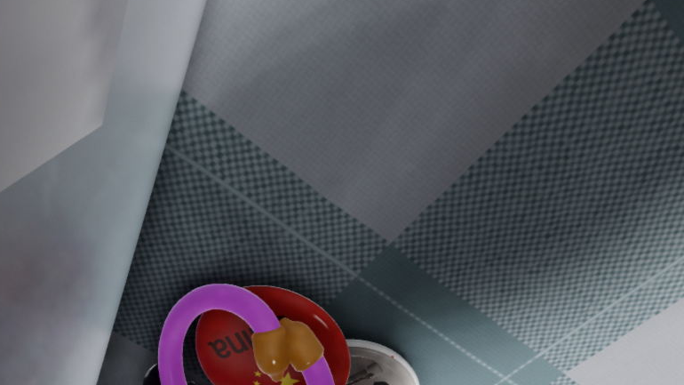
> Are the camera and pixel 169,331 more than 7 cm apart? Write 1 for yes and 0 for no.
1
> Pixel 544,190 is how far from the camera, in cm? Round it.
11 cm.
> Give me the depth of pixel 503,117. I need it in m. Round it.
0.10 m.
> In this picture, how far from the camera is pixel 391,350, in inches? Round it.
5 in.
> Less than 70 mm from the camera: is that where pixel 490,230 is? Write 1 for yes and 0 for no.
0
